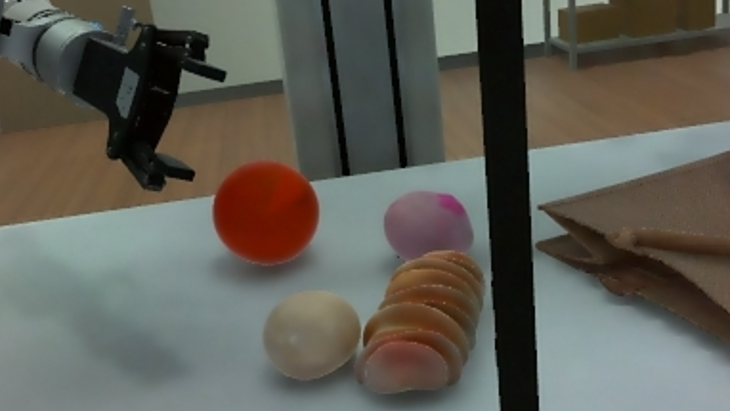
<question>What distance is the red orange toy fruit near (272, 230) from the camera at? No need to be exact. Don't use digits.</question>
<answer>sixty-six centimetres</answer>
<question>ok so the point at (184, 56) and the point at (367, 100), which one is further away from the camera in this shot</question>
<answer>the point at (367, 100)</answer>
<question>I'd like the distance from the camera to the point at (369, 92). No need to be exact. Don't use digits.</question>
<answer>one hundred nine centimetres</answer>
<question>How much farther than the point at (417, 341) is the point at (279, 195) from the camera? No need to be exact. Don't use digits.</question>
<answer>sixteen centimetres</answer>
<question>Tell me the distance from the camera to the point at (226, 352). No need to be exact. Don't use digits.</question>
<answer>fifty-seven centimetres</answer>
